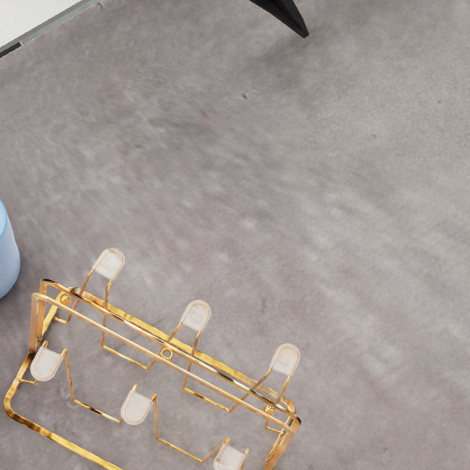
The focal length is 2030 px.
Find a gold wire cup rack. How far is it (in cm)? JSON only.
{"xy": [226, 465], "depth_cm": 159.3}
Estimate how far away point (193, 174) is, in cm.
181.9
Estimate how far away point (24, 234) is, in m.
1.785
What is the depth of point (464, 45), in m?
1.887
